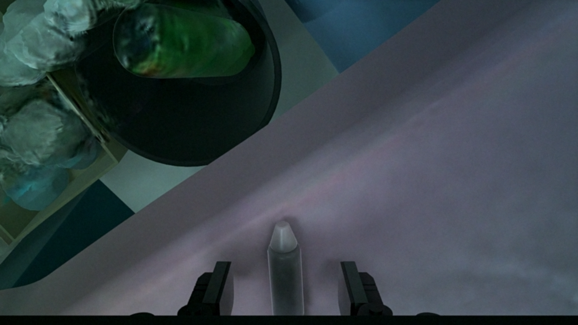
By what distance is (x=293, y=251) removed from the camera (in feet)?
0.672

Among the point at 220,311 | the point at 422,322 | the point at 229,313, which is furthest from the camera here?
the point at 229,313

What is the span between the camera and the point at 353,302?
172mm

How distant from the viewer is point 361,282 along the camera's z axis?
7.34 inches

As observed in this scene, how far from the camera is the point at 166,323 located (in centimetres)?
4.7

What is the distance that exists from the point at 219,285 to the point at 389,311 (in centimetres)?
6.7

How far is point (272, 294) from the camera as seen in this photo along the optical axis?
0.216 m

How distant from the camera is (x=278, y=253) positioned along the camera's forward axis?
20.4 cm

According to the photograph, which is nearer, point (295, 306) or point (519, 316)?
point (519, 316)

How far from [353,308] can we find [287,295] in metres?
0.047

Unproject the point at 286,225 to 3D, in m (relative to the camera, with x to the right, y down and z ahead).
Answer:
(-0.001, 0.028, 0.203)

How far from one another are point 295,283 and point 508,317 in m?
0.168

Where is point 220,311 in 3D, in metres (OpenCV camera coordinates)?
(-0.026, 0.056, 0.174)

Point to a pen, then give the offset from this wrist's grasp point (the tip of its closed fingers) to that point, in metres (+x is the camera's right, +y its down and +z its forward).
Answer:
[290, 276], offset (0.002, -0.003, 0.001)

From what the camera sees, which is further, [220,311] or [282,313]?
[282,313]

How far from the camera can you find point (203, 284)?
7.60 inches

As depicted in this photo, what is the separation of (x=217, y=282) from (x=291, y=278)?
3.7 centimetres

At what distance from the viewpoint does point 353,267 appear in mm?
199
